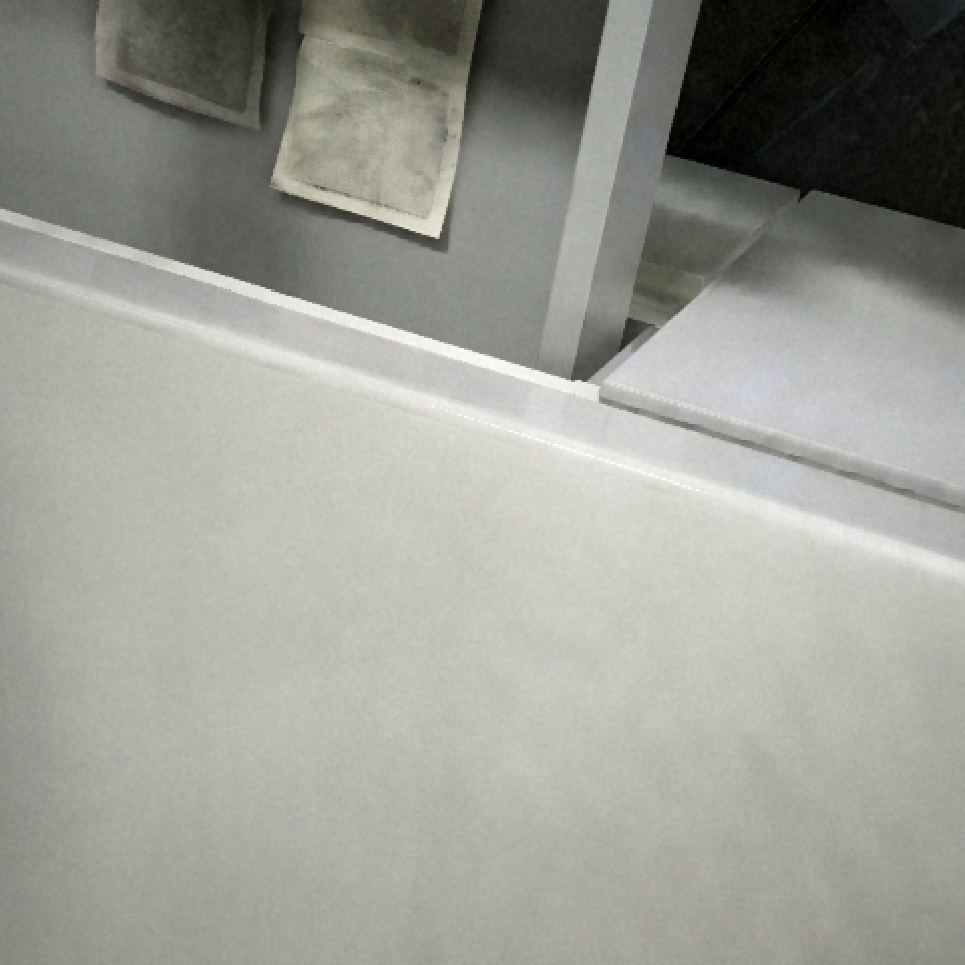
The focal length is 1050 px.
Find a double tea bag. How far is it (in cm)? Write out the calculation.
Position in the image: (389, 135)
Endpoints: (293, 90), (463, 120)
Span in pixels = sqrt((463 - 293)^2 + (120 - 90)^2) = 173 px
Physical span: about 7.3 cm
Depth = focal length * physical span / span in pixels = 1050 * 7.3 / 173 = 44.3 cm
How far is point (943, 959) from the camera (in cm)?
26.2
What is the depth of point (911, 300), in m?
0.534
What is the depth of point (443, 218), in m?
0.424
